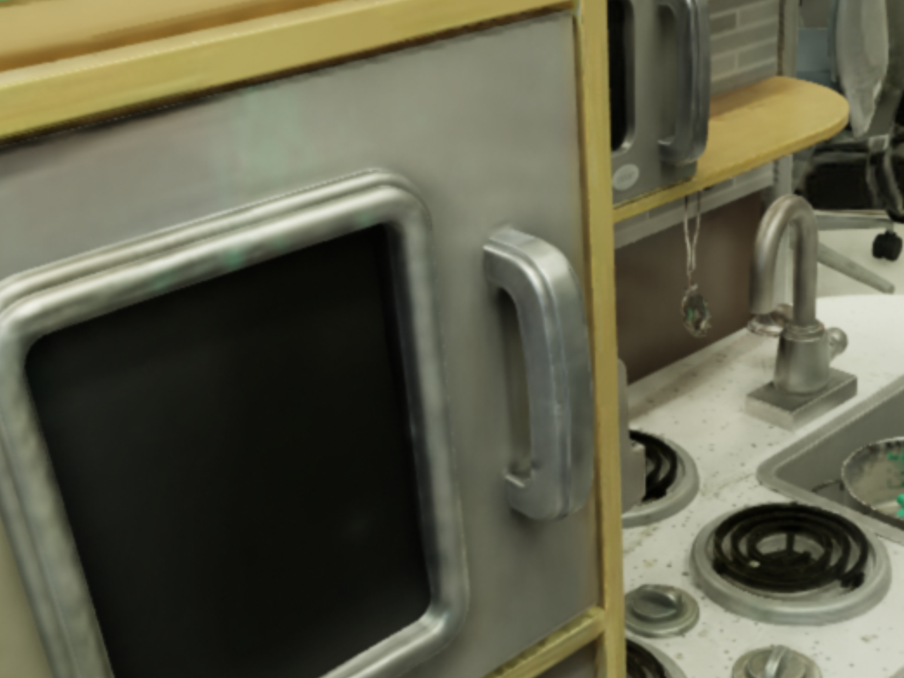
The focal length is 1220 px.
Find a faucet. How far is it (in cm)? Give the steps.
Position in the image: (778, 401)
Opposite edges: (744, 407), (834, 351)
Apparent size = √((834 − 744)² + (407 − 351)²) = 106 px
Real size ≈ 8.9 cm
Distance from the camera = focal length × real size ÷ apparent size = 1220 × 8.9 ÷ 106 = 102.4 cm
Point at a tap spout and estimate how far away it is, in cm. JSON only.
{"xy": [781, 210], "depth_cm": 90.8}
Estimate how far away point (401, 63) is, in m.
0.358
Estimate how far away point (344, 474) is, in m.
0.394
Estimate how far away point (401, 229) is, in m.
0.366
